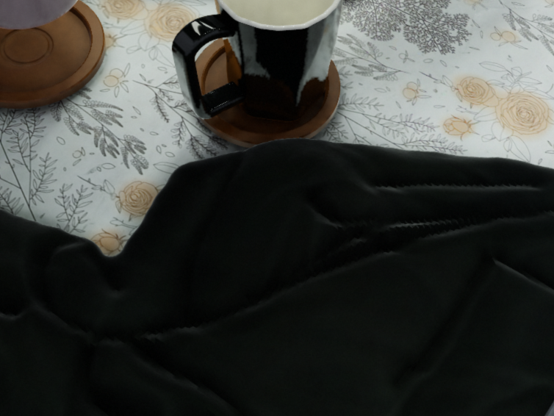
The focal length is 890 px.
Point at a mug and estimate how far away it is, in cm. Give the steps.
Position in the image: (265, 5)
Opposite edges: (180, 29), (337, 35)
Span in the image = √((337 - 180)² + (35 - 29)²) = 157 px
Real span ≈ 10.3 cm
Depth = focal length · real span / span in the image = 890 · 10.3 / 157 = 58.4 cm
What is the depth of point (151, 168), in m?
0.614
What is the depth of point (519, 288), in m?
0.547
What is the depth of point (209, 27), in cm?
54.8
